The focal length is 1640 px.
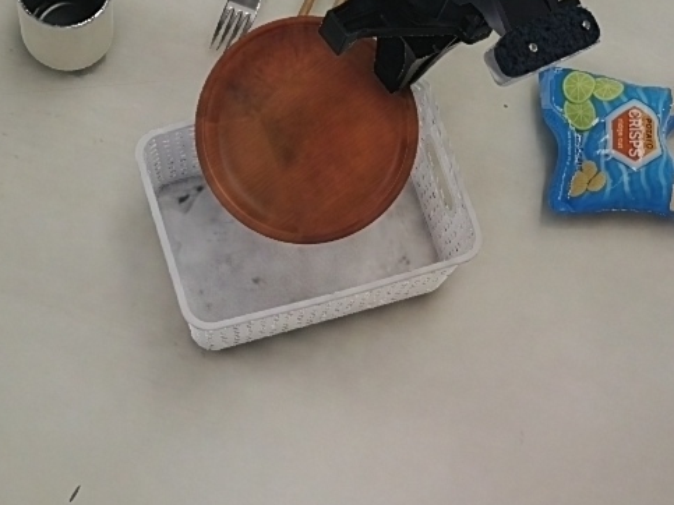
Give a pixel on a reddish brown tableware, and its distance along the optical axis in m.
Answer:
(288, 96), 1.077 m

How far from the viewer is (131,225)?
1.211 metres

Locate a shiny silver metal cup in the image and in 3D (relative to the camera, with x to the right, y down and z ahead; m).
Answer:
[56,18], at (-0.209, -0.175, 1.249)

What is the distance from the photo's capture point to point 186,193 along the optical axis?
4.008 feet

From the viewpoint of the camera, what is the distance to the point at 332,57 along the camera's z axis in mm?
1071

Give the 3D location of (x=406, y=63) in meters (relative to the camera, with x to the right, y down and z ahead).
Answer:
(0.043, -0.116, 1.014)

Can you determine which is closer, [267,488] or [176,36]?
[267,488]

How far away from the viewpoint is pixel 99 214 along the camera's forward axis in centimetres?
121.1

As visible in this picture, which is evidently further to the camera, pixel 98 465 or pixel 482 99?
pixel 482 99

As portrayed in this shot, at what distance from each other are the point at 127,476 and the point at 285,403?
0.122 m

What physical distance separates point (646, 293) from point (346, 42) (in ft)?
1.312

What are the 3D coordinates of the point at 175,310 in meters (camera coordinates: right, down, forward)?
(-0.117, 0.042, 1.194)

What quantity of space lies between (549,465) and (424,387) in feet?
0.351

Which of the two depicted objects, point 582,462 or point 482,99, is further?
point 482,99

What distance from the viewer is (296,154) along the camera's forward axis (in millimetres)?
1077

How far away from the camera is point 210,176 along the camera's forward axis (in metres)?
1.079

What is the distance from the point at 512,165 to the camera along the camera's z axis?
126.1cm

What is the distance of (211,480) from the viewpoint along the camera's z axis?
115.8 centimetres

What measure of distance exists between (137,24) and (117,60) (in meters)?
0.034
